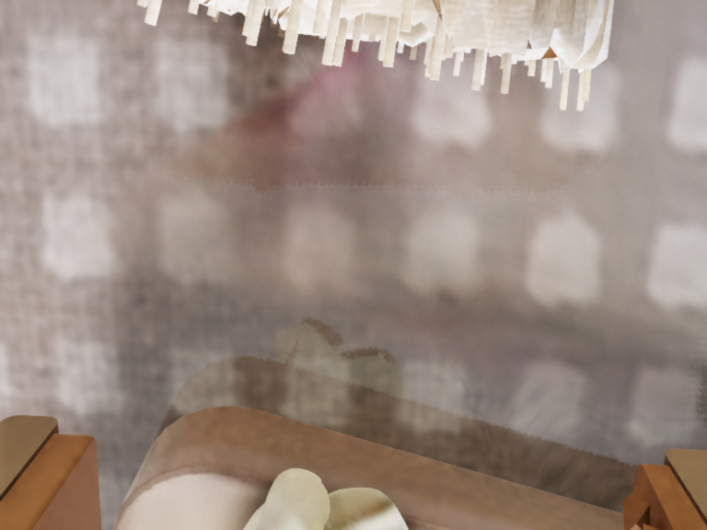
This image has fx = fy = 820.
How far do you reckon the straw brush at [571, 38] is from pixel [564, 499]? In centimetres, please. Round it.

9

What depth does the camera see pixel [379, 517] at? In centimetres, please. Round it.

11

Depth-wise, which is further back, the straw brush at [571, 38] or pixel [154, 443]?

pixel [154, 443]

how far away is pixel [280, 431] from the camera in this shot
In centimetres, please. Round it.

13

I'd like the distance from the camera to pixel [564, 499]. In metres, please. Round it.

0.14

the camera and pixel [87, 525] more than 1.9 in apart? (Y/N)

Y

